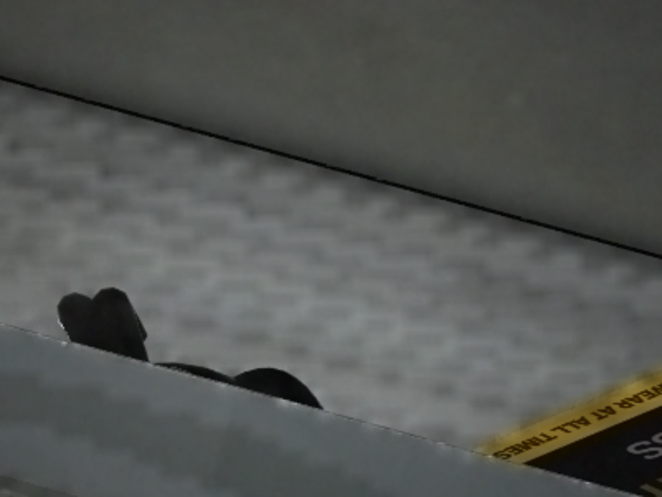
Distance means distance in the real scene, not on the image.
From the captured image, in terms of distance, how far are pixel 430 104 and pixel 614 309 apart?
0.043 meters

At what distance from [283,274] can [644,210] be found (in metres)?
0.062

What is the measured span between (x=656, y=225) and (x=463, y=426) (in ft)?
0.207

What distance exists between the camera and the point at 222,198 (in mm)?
661

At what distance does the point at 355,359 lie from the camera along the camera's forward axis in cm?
63.5

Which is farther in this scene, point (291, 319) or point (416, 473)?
point (291, 319)

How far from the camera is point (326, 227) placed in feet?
2.171

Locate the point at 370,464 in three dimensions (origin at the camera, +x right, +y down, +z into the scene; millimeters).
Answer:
(3, 15, 299)

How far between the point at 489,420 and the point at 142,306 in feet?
0.178

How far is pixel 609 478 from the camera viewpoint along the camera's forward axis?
0.616 metres

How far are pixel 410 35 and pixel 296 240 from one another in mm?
36

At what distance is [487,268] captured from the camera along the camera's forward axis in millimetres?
663

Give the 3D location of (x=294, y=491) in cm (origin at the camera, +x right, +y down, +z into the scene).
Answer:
(-0.3, 1.7, 29.5)

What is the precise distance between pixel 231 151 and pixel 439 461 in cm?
37.3

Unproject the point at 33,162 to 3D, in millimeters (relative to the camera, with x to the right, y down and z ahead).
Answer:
(-46, -13, 658)

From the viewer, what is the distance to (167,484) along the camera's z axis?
0.292 metres

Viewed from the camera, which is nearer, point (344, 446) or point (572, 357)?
point (344, 446)

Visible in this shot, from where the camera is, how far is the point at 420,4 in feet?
2.156

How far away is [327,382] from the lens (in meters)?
0.629

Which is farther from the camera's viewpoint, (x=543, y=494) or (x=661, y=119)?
(x=661, y=119)

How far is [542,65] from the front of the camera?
25.99 inches
